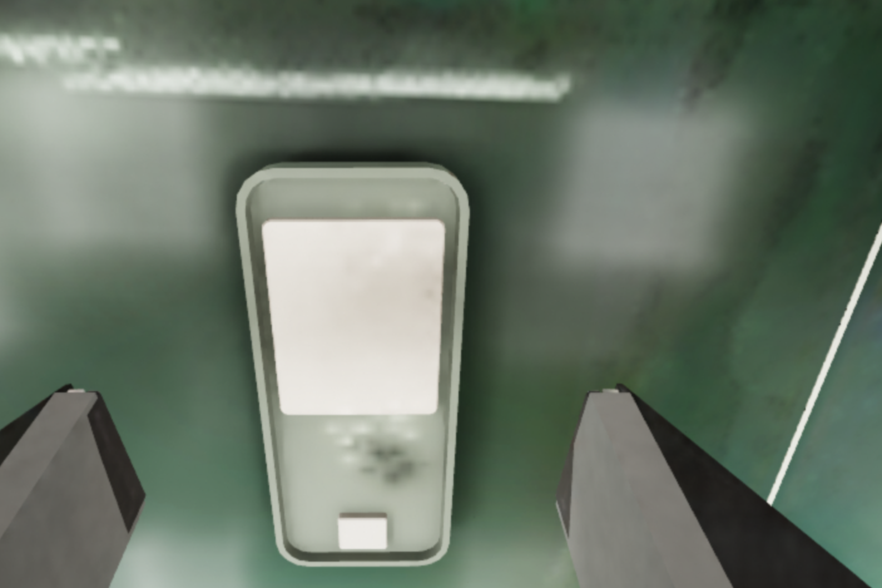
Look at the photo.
the handset at (381,489) span across	5.0 centimetres
